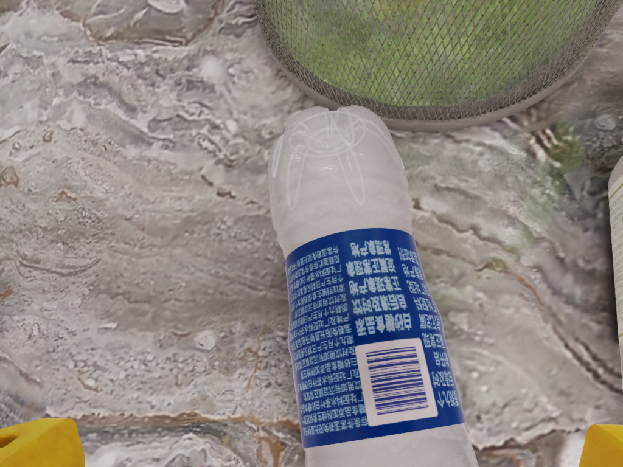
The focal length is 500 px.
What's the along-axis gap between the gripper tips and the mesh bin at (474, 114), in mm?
213 mm
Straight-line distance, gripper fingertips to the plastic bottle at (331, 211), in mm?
118 mm
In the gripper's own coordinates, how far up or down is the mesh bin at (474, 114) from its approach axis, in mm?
up 25 mm
